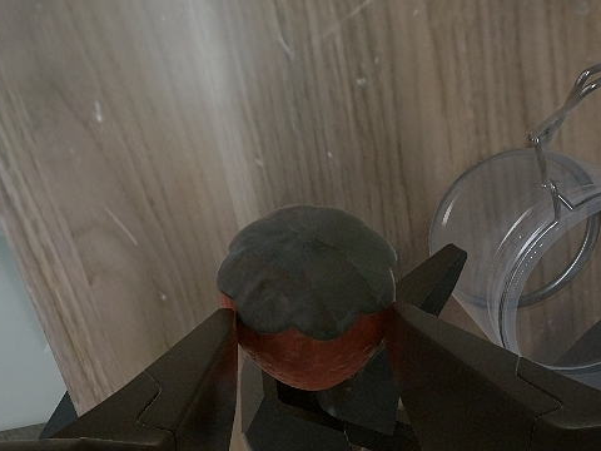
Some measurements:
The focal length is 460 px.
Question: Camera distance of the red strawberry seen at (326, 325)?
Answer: 9.4 cm

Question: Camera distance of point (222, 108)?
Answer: 20.0 cm

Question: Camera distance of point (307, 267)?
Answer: 9.9 cm

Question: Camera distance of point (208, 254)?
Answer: 22.0 cm

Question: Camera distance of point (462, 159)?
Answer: 21.7 cm

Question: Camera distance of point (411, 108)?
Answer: 20.8 cm

